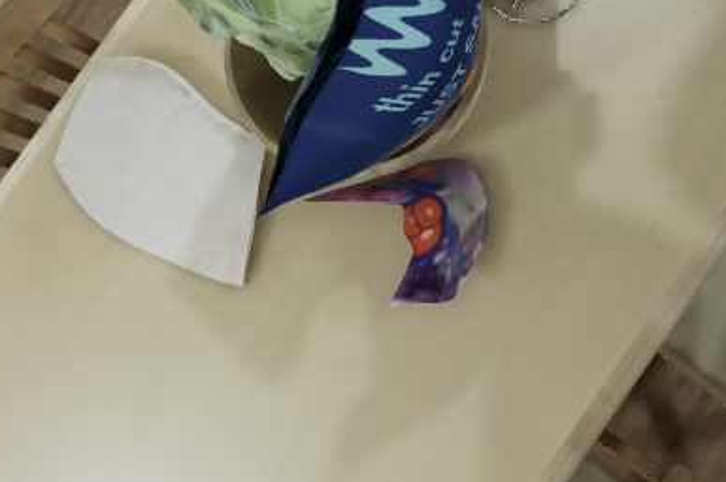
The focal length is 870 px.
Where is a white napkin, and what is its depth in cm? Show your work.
Pixel: (166, 172)
Edges: (136, 246), (202, 98)
Apparent size = sqrt((202 - 136)**2 + (246 - 98)**2) = 162 px
Real size ~ 19.3 cm
Depth = focal length * real size / apparent size = 870 * 19.3 / 162 = 103.6 cm
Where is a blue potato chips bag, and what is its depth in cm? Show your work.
Pixel: (395, 40)
Edges: (332, 21), (476, 58)
Apparent size = sqrt((476 - 332)**2 + (58 - 21)**2) = 149 px
Real size ~ 12.6 cm
Depth = focal length * real size / apparent size = 870 * 12.6 / 149 = 73.6 cm
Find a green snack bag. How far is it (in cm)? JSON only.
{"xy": [266, 10], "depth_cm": 90.1}
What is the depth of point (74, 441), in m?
1.005
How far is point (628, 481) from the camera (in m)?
1.233
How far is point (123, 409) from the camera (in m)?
1.002
